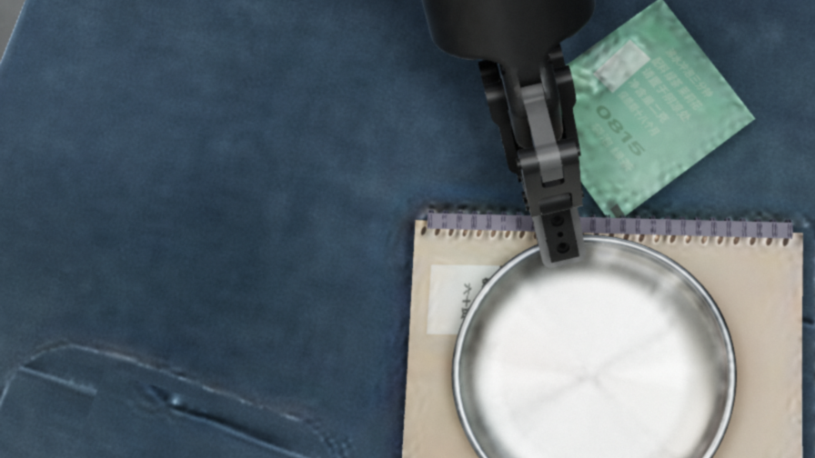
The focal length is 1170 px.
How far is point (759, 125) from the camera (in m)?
0.625
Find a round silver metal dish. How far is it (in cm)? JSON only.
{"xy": [614, 387], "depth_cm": 58.7}
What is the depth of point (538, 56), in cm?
49.3
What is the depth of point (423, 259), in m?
0.612
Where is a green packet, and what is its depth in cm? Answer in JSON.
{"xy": [675, 99], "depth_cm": 62.3}
